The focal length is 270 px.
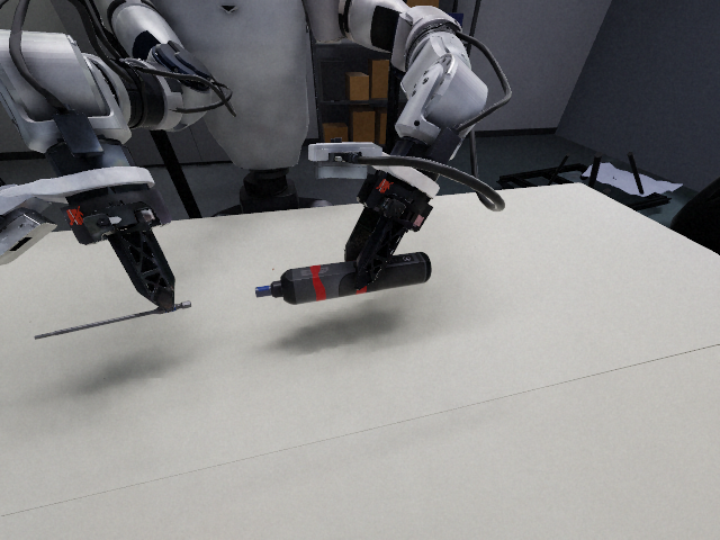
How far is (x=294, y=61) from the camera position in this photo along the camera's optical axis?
43.9cm

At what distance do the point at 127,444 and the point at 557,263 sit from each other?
0.532 m

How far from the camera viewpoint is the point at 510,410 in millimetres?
245

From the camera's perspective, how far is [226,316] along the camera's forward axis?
0.325 meters

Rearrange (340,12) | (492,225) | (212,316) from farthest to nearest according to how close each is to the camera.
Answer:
1. (492,225)
2. (340,12)
3. (212,316)

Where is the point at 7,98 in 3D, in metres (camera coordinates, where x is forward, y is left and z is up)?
(0.177, 0.228, 0.111)

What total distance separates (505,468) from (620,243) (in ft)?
1.401

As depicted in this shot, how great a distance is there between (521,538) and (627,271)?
1.252 ft

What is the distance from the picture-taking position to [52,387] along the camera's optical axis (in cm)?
26.0

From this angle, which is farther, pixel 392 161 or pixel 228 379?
pixel 228 379

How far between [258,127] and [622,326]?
61.5 centimetres

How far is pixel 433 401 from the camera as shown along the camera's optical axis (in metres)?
0.251

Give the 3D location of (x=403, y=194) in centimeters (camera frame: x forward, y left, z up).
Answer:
(23.5, -3.7, 6.5)

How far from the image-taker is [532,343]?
0.975ft

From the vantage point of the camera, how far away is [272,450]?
221 mm

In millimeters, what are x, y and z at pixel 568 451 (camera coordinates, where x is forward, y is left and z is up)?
(221, -168, -146)

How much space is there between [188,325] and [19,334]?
0.598 ft

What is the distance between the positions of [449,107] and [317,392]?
0.887 ft

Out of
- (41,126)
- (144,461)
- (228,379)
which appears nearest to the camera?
(41,126)

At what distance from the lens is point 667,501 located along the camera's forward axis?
0.648ft

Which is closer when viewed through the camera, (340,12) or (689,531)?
(689,531)

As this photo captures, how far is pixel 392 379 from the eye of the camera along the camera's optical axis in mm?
266

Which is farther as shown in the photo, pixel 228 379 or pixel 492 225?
pixel 492 225
